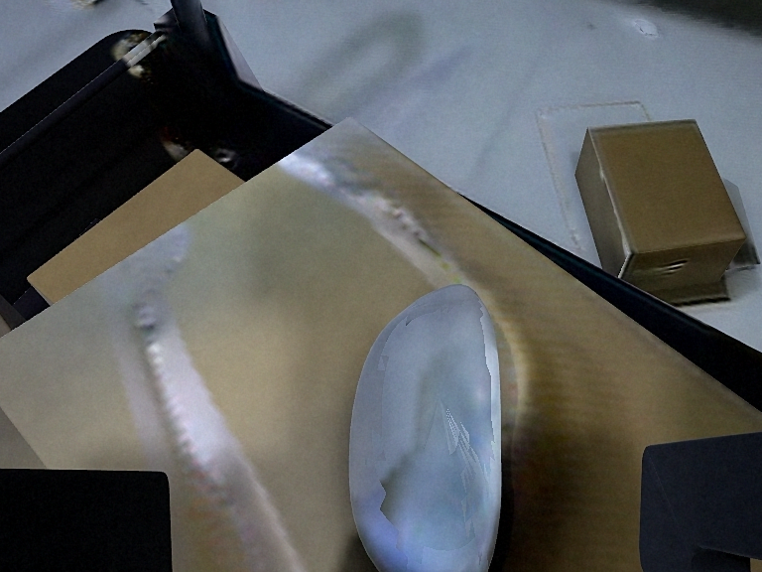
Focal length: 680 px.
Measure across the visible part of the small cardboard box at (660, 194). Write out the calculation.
Real size ≈ 16.3 cm
Edge pixels: (639, 123), (687, 285)
Size in pixels = √((687 − 639)² + (285 − 123)²) = 169 px
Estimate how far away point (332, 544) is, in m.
0.123
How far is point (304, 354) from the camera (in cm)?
14.3
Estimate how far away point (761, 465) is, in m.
0.054
